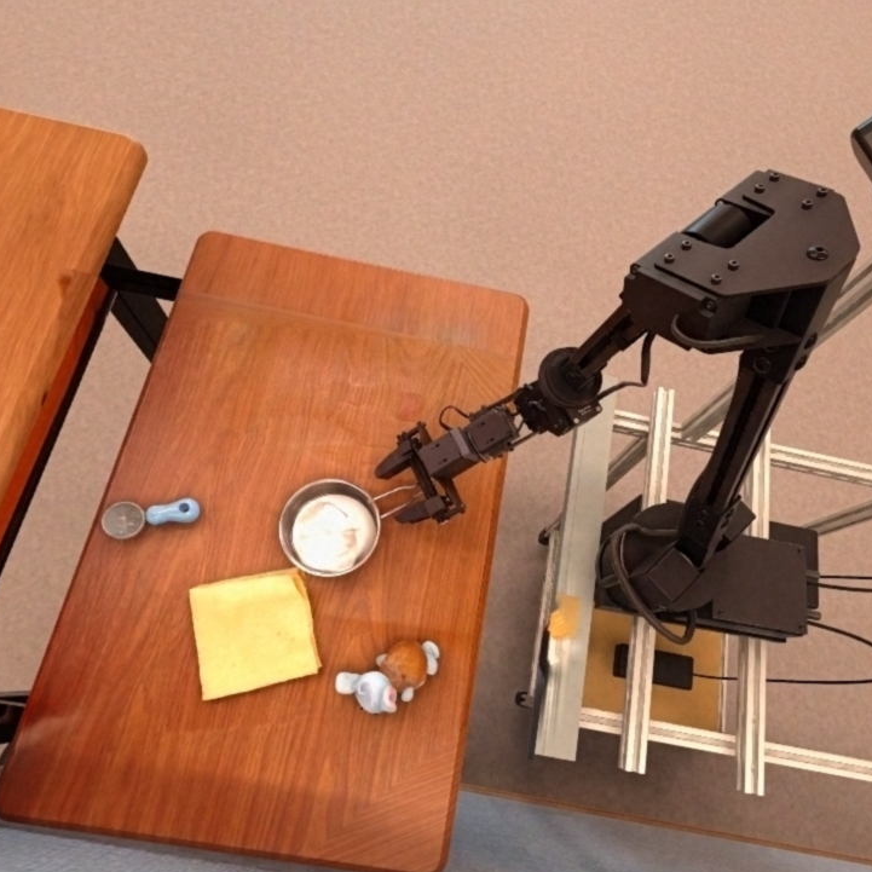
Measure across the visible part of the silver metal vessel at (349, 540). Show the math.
True size: about 9.2 cm
Edge pixels: (348, 573), (352, 482)
Size in pixels = sqrt((352 - 348)^2 + (573 - 482)^2) = 91 px
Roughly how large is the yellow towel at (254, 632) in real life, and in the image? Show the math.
True size: about 10.7 cm
Edge pixels: (195, 643), (313, 622)
Size in pixels = sqrt((313 - 195)^2 + (643 - 622)^2) = 120 px
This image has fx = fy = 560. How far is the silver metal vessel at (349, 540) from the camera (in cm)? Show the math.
Depth = focal length * true size / size in pixels = 560 * 9.2 / 91 = 56.6 cm
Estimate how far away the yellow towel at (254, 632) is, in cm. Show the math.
Depth = focal length * true size / size in pixels = 560 * 10.7 / 120 = 49.9 cm
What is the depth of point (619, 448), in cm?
136.1
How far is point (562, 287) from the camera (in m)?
1.481
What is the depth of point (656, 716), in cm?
103.3
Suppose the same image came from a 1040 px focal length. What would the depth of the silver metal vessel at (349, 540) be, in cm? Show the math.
Depth = focal length * true size / size in pixels = 1040 * 9.2 / 91 = 105.1 cm
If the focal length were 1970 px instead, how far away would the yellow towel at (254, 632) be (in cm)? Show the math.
Depth = focal length * true size / size in pixels = 1970 * 10.7 / 120 = 175.7 cm
